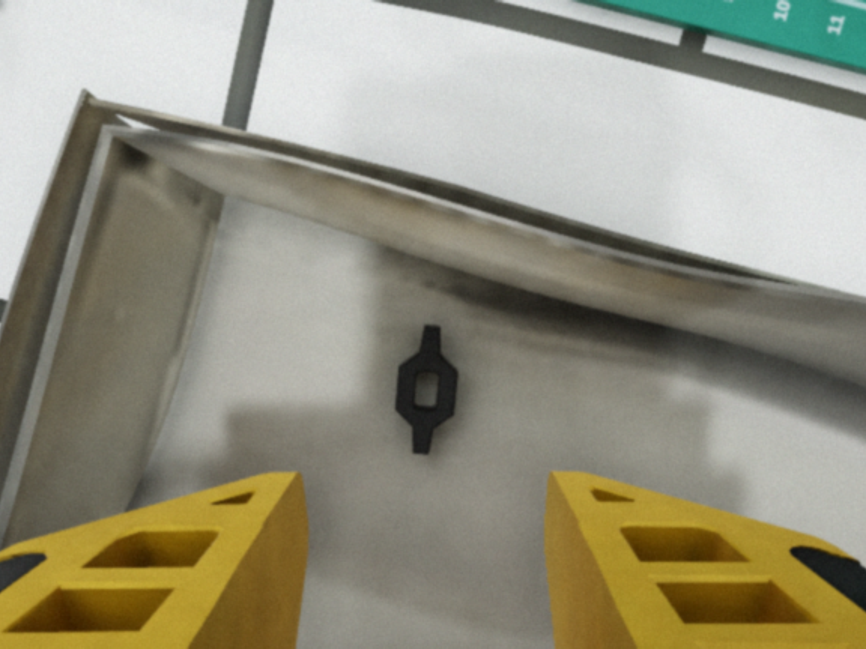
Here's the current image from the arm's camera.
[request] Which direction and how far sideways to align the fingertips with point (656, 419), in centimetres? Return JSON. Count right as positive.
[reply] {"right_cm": 4.3}
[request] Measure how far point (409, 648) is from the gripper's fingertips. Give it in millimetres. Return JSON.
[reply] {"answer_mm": 51}
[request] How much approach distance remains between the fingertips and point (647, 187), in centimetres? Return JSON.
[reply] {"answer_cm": 4.5}
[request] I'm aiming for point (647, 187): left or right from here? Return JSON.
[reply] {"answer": "right"}
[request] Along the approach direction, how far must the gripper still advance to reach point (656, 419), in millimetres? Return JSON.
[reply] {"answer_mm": 27}
